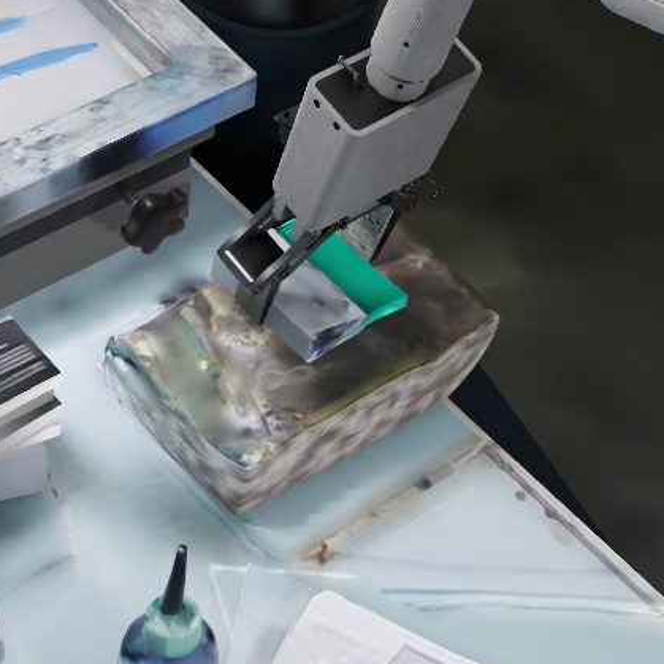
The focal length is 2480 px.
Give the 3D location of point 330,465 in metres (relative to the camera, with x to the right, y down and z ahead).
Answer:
(-0.001, 0.081, 1.509)

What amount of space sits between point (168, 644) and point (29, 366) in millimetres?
221

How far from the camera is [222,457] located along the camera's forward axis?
57.08 inches

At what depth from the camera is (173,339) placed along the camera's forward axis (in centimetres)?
150.4

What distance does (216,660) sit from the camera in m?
1.299

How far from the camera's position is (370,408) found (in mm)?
1494

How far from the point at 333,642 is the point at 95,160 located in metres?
0.329

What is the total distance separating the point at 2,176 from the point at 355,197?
23.6 cm

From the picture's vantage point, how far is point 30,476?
1.466m

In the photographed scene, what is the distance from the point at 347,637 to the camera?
140.8 cm

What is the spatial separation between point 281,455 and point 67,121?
0.810 feet

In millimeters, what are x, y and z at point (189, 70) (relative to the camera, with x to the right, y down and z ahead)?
(-89, -164, 1554)

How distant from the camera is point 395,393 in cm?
150.3

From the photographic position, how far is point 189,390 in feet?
4.852

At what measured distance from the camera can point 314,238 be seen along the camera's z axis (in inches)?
54.85

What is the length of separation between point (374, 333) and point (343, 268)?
0.149ft

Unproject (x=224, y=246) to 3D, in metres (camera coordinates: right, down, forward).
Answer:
(-0.061, -0.048, 1.403)
